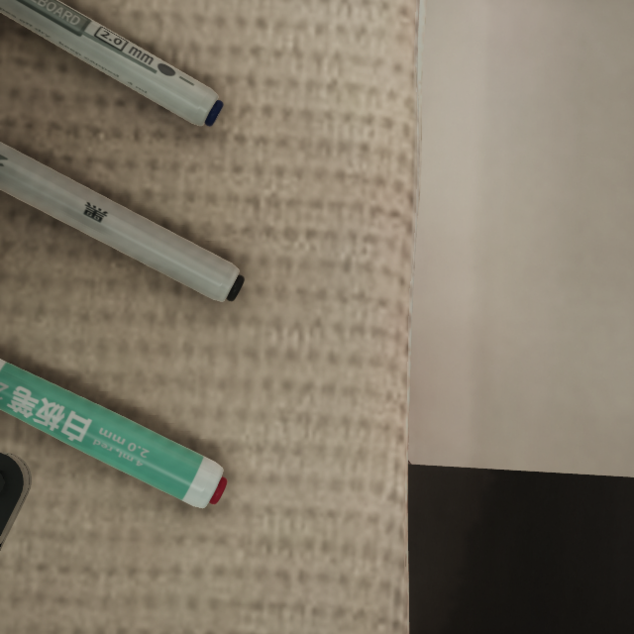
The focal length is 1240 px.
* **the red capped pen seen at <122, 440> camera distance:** 43.8 cm
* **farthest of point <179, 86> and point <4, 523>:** point <179, 86>
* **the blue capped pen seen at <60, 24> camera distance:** 45.2 cm
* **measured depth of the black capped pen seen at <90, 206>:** 44.7 cm
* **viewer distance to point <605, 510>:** 62.3 cm
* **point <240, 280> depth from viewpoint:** 45.6 cm
